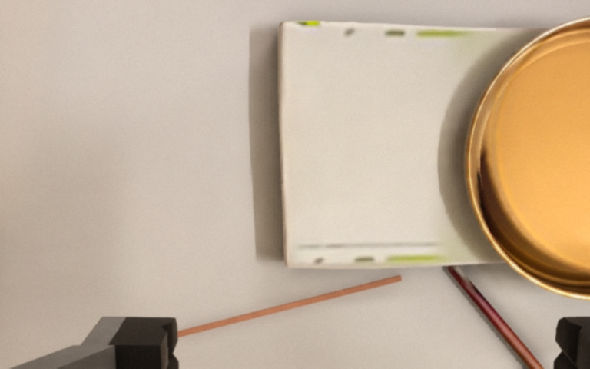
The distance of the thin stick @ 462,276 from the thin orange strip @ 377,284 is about 5 cm.
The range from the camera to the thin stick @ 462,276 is 39 cm.
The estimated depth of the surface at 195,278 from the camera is 39 cm.
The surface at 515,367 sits 40 cm from the camera.
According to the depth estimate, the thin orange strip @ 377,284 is 39 cm from the camera.
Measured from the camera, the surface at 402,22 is 39 cm away.
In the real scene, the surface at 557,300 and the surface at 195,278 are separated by 21 cm, point to point.
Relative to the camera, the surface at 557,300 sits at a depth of 40 cm.
